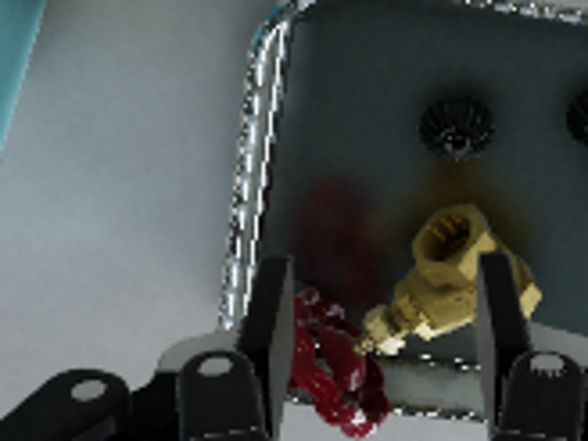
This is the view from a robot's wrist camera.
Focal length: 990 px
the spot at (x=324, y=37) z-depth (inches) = 10.1
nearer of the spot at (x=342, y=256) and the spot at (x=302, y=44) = spot at (x=302, y=44)
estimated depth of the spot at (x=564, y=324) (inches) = 13.3
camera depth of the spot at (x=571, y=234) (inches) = 12.0
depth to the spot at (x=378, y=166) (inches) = 11.4
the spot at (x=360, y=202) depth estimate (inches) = 11.8
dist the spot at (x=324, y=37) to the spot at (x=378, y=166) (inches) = 1.9
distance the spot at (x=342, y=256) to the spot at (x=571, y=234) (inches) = 2.9
